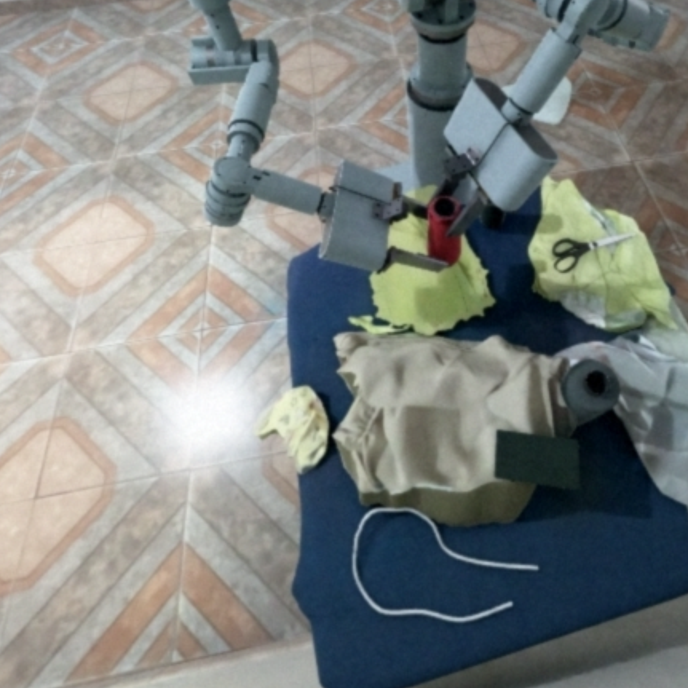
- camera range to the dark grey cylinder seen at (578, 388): 0.580m.
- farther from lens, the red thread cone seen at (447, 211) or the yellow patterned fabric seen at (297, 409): The yellow patterned fabric.
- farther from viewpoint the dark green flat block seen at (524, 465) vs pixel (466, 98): The dark green flat block seen at (524, 465).
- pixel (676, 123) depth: 1.603m.
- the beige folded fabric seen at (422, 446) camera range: 0.683m.
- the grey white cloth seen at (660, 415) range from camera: 0.655m.
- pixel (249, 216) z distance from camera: 1.886m.
